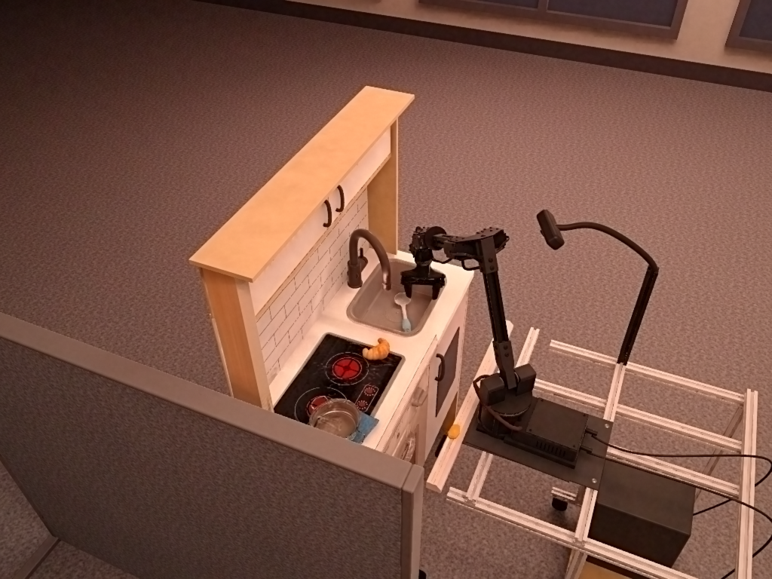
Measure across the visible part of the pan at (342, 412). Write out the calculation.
Real span ~ 10.4 cm
Edges: (310, 406), (359, 424)
Span in pixels = sqrt((359 - 310)**2 + (424 - 406)**2) = 52 px
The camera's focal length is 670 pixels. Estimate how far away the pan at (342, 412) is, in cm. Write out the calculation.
Distance = focal length * real span / span in pixels = 670 * 10.4 / 52 = 134.0 cm
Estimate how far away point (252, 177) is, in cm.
315.3
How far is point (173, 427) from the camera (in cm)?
108.3
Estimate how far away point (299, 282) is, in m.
1.395
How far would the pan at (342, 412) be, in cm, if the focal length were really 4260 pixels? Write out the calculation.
Distance = focal length * real span / span in pixels = 4260 * 10.4 / 52 = 852.0 cm
